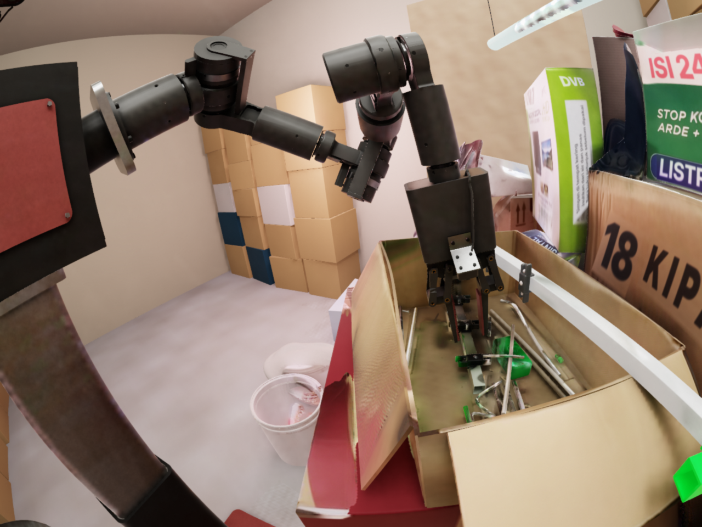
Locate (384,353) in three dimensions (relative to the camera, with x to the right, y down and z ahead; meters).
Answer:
(0.033, 0.089, 0.299)

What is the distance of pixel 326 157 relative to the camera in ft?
1.868

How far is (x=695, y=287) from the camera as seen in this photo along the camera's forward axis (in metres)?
0.170

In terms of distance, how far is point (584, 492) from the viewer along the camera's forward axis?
0.124m

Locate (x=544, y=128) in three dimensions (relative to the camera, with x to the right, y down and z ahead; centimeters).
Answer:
(32.6, -22.7, 42.7)

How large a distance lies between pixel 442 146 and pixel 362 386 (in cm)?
27.5

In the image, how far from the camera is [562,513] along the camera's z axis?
11.9cm

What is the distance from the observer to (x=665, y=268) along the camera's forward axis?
8.45 inches

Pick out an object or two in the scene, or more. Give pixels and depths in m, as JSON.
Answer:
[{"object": "white pole", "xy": [633, 363], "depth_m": 0.168}]

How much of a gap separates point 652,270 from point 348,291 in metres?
0.590

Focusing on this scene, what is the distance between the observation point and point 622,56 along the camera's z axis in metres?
0.263

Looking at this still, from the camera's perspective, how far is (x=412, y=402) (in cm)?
20.9

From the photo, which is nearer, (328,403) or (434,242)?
(434,242)

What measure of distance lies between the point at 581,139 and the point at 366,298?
417mm

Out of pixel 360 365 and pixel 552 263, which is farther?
pixel 552 263

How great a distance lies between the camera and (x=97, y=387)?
1.049ft

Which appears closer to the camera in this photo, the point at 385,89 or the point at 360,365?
the point at 385,89

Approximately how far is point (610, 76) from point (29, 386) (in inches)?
35.20
